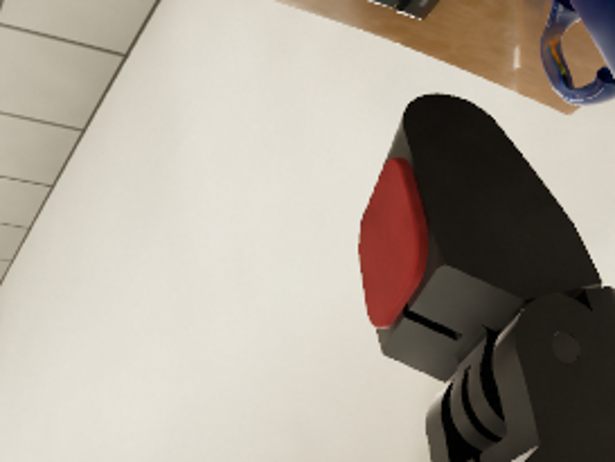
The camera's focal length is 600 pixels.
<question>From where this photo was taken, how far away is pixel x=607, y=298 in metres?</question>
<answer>I'd say 0.11 m.</answer>
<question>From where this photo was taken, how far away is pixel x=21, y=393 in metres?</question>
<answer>I'd say 1.70 m.</answer>
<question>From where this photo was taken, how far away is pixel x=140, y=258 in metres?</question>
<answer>I'd say 1.03 m.</answer>
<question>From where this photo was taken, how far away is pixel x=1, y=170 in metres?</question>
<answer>I'd say 1.56 m.</answer>
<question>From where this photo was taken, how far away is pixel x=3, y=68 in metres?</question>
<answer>I'd say 1.20 m.</answer>
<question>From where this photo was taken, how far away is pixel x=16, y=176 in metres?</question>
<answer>I'd say 1.61 m.</answer>
